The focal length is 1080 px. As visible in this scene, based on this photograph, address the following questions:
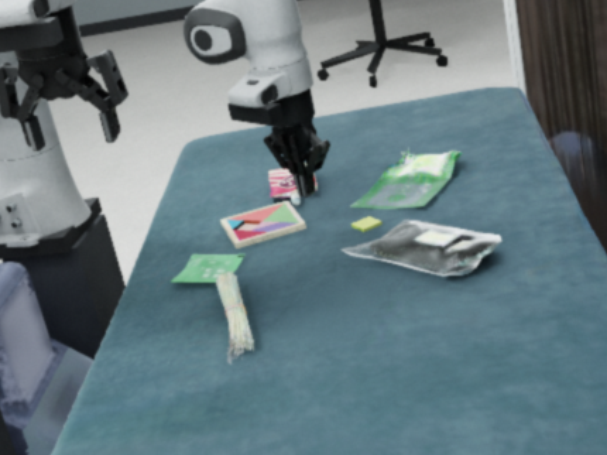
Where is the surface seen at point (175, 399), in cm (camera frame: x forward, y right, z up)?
(131.8, -15.4, -20.8)

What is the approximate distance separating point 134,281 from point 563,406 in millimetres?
756

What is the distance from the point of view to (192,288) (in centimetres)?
159.8

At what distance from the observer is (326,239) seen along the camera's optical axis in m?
1.666

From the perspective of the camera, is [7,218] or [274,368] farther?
[7,218]

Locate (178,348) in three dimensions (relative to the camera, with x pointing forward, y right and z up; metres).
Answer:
(1.436, -0.164, -0.159)

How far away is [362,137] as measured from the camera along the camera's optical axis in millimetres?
2078

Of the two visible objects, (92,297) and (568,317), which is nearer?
(568,317)

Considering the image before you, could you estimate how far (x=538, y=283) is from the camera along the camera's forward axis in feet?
4.600

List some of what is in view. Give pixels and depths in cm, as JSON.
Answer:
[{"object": "wooden tangram board", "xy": [263, 238], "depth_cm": 170.8}, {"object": "green flat sachet", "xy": [203, 263], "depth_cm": 165.0}, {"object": "black bag", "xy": [405, 240], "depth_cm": 154.0}]

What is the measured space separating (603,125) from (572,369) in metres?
1.233

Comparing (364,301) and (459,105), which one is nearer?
(364,301)

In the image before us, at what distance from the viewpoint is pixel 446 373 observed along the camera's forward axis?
1250mm

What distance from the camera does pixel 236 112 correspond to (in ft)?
5.262

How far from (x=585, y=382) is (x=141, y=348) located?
0.597 metres

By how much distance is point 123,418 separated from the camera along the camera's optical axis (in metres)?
1.300

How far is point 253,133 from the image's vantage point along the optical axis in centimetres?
223.5

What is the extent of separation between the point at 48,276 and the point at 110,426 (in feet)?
2.106
